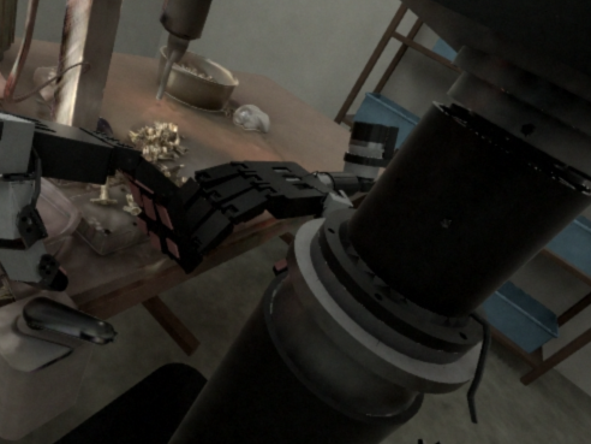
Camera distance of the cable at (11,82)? Somewhere near 42.1 cm.
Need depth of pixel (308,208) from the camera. 59.1 cm.
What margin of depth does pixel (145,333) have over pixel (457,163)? Roughly 111.1 cm.
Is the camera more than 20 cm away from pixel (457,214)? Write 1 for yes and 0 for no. 1
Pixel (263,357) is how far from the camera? Roughly 31.9 cm from the viewpoint.
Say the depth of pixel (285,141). 121.3 cm or so.
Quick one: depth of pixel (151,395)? That's 79.1 cm.
